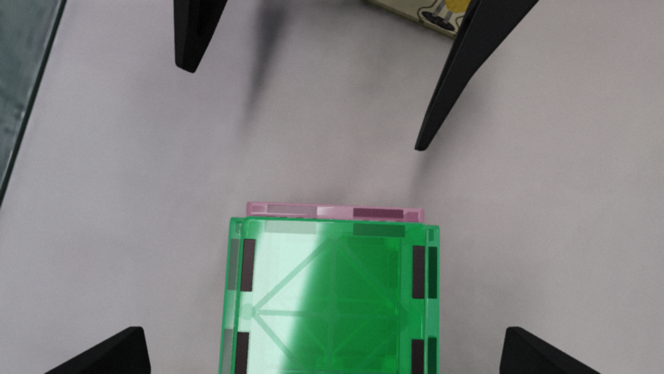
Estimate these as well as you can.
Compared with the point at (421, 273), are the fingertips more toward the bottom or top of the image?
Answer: bottom
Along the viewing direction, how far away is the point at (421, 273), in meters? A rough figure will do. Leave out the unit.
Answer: 0.18
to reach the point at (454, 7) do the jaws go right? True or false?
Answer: true
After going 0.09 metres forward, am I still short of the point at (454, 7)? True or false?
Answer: true
